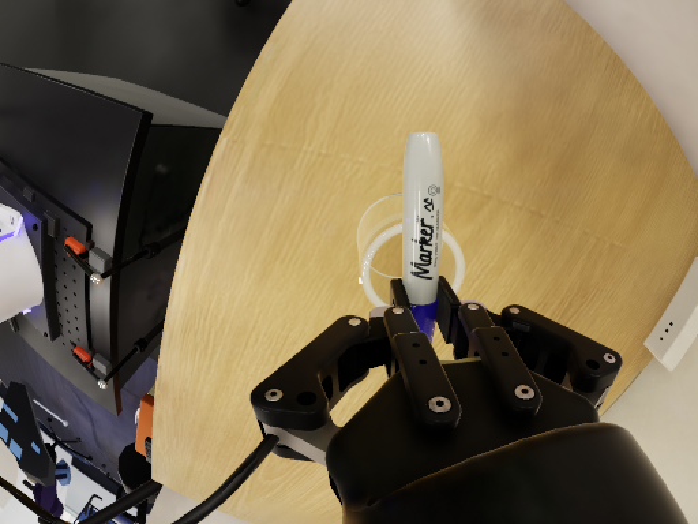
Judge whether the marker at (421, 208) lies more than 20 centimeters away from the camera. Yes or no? no
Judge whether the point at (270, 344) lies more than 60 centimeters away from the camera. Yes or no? no
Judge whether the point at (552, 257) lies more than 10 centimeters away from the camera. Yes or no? yes
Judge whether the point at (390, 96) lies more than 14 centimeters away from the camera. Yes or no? yes
